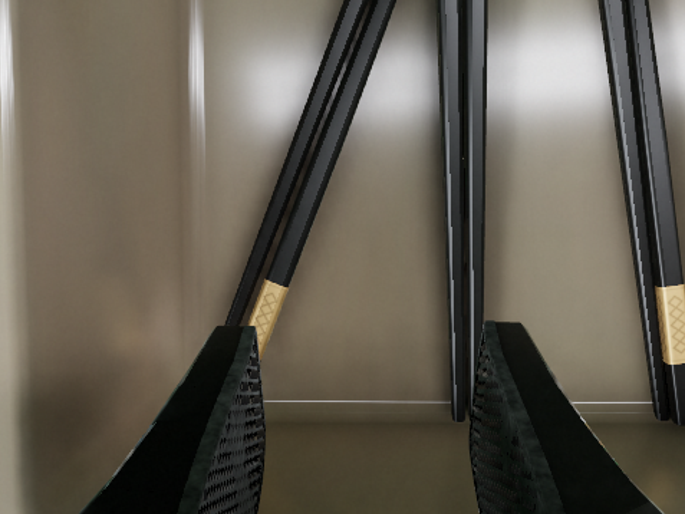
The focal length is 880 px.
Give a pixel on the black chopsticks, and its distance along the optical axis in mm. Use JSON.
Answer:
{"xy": [453, 223], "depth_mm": 254}

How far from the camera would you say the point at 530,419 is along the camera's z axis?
0.101 metres

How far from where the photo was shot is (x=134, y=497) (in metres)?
0.091

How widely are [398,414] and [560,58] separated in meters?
0.117

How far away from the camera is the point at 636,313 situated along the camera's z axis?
263mm

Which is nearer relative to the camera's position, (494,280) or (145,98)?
(145,98)

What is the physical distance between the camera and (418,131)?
0.260 meters

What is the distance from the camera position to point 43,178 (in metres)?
0.188

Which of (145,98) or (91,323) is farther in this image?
(145,98)

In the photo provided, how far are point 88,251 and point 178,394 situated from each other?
0.109 m

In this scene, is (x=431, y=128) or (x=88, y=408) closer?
(x=88, y=408)

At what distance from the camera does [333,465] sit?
0.785 ft

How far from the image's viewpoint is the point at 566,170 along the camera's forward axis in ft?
0.854

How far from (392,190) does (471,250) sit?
0.098ft

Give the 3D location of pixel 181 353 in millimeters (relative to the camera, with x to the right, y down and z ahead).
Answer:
(-48, 29, 261)

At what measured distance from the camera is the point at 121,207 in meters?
0.222

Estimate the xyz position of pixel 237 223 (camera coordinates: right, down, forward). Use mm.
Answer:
(-31, -10, 264)

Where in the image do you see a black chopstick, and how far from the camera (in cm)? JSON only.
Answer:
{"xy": [239, 306], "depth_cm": 26.0}

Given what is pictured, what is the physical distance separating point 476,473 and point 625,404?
153 millimetres
